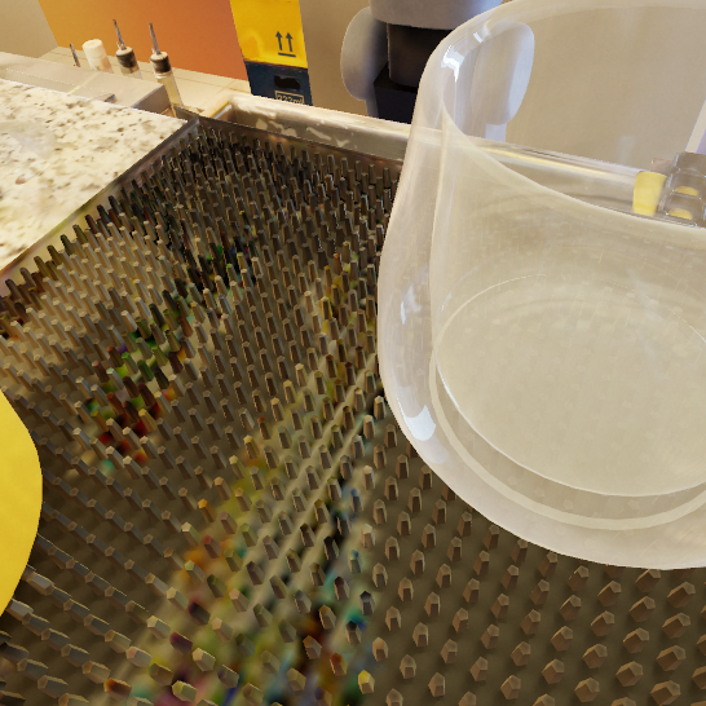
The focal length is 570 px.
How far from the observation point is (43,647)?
0.433 feet

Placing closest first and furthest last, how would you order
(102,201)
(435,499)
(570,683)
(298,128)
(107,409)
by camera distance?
(570,683) → (435,499) → (107,409) → (102,201) → (298,128)

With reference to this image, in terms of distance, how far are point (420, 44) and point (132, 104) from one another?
1.372 ft

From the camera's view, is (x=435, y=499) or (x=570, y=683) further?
(x=435, y=499)

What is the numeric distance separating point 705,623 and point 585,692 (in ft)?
0.103

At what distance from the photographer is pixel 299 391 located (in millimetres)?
168

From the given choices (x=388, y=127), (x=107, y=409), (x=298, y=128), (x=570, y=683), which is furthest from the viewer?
(x=298, y=128)

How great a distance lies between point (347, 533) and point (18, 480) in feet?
0.247

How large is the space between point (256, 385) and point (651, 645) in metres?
0.111

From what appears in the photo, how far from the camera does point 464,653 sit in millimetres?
126

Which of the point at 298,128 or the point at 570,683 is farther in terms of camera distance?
the point at 298,128

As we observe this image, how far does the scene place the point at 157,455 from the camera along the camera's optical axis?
0.158 metres

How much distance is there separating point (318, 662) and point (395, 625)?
18 mm

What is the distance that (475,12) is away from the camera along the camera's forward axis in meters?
0.718

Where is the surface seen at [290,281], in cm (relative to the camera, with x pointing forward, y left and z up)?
(19.1, 2.1, 2.5)

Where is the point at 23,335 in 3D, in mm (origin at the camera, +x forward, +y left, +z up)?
(186, 109, 6)

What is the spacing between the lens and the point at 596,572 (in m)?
0.134

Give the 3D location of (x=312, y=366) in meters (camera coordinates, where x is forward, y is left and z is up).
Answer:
(0.170, 0.012, -0.003)

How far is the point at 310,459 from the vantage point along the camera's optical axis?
0.155 m

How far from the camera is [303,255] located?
197 mm

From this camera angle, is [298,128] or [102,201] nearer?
[102,201]

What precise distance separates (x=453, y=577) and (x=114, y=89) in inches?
34.92

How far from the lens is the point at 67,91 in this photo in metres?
0.792
